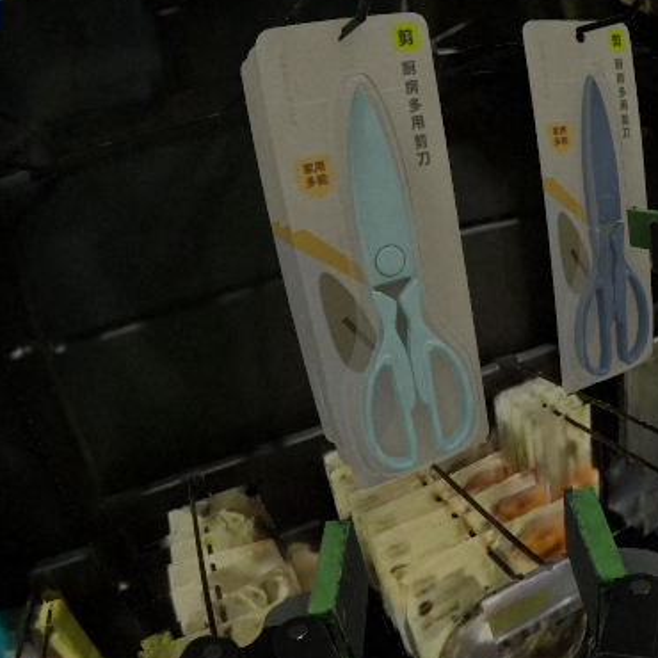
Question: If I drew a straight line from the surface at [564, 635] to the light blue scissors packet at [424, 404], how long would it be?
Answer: 28.3 centimetres

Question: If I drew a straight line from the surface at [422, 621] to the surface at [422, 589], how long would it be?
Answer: 3.2 centimetres

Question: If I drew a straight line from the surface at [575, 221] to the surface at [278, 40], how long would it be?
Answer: 22.9 centimetres

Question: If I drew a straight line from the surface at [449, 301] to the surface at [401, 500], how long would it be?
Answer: 22.5 centimetres

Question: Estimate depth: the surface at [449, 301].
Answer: 33.3 centimetres

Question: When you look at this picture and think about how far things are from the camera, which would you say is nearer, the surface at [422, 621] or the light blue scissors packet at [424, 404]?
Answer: the light blue scissors packet at [424, 404]

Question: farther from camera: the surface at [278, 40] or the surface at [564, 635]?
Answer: the surface at [564, 635]

